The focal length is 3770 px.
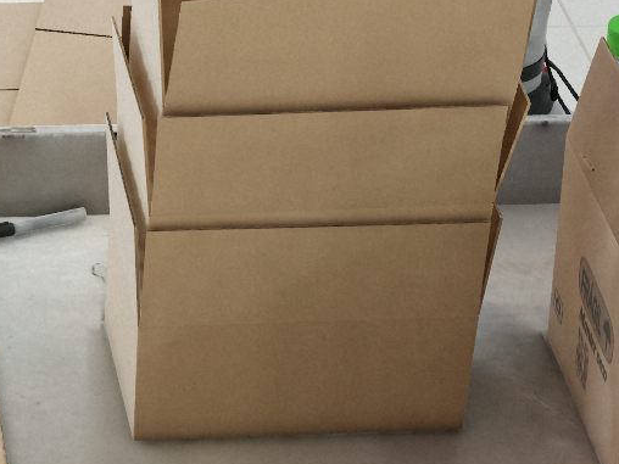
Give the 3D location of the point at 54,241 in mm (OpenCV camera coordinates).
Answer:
(-274, 10, 4044)

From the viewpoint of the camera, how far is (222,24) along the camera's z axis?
349.8 centimetres

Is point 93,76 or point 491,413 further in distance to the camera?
point 93,76

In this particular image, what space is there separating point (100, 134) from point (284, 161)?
51.4 centimetres

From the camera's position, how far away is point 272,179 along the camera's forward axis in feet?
11.78

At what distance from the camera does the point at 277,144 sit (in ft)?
11.71

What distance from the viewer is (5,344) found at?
12.655 ft

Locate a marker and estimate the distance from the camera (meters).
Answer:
(27, 223), 4.046 meters

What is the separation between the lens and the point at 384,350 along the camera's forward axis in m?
3.72

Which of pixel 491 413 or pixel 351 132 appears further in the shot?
pixel 491 413

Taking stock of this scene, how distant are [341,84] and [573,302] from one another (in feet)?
1.37

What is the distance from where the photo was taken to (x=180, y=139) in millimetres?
3547

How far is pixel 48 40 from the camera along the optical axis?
181.78 inches

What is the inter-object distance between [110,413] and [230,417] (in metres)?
0.13

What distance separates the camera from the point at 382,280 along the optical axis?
12.046ft

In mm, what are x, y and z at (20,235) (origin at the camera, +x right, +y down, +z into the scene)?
(-311, 4, 4050)

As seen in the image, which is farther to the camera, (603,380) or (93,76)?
(93,76)

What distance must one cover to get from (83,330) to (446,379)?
1.309 ft
